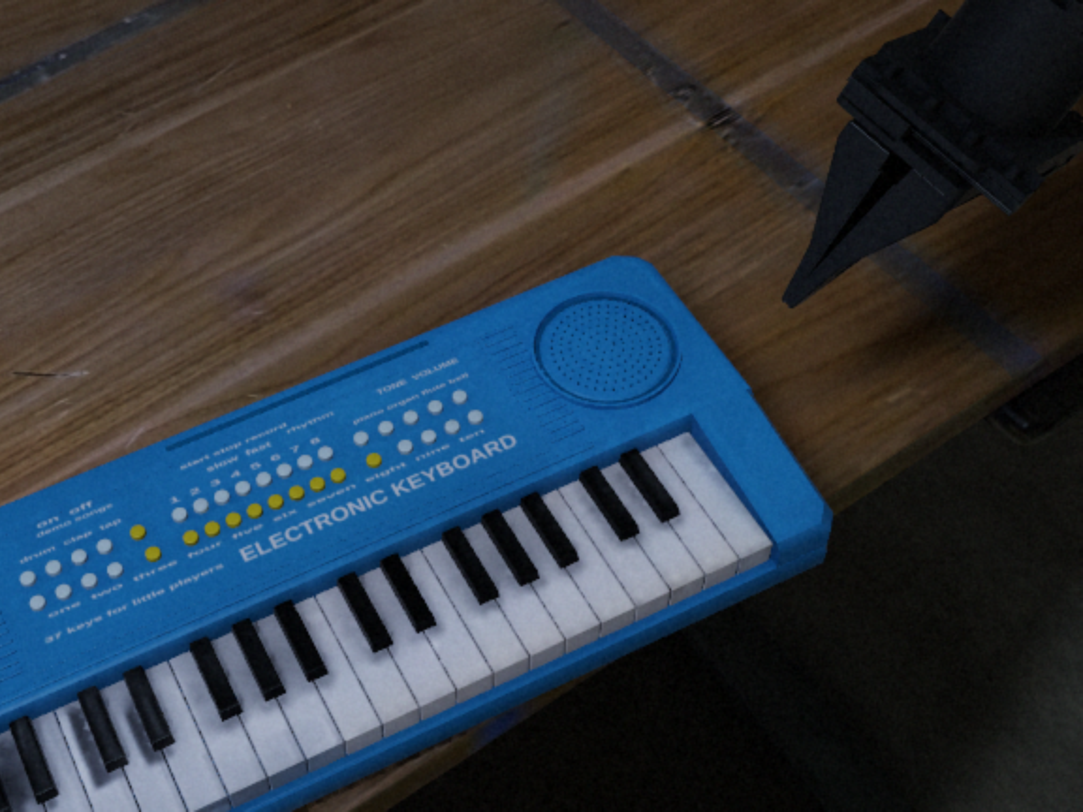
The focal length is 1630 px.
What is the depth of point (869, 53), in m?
0.896
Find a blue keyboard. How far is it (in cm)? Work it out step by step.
Pixel: (565, 429)
Edges: (217, 417), (365, 776)
Span in pixels = √((365 − 217)² + (776 − 417)²) = 388 px
Real span ≈ 17.1 cm
Distance = focal length × real span ÷ span in pixels = 1630 × 17.1 ÷ 388 = 71.8 cm
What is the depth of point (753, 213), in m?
0.831
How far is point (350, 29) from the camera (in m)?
0.938
